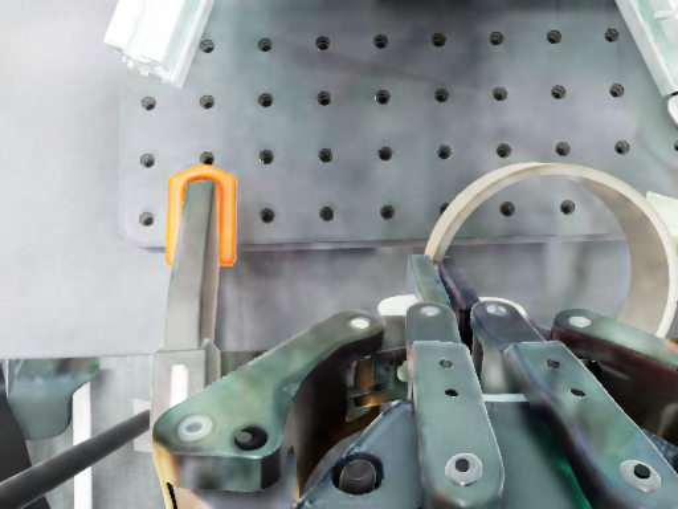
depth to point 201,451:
8.0 cm
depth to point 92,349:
22.0 cm
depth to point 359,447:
8.8 cm
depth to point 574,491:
7.7 cm
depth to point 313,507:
7.6 cm
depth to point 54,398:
90.1 cm
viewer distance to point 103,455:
80.4 cm
